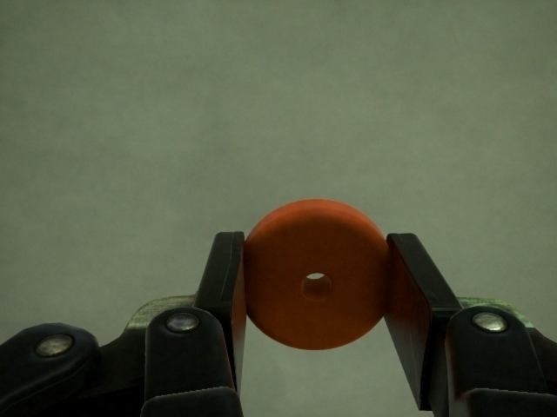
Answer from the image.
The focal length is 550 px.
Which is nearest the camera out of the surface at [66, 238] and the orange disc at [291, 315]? orange disc at [291, 315]
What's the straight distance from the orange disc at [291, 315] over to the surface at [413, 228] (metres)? 0.162
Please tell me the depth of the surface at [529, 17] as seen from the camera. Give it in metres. 0.240
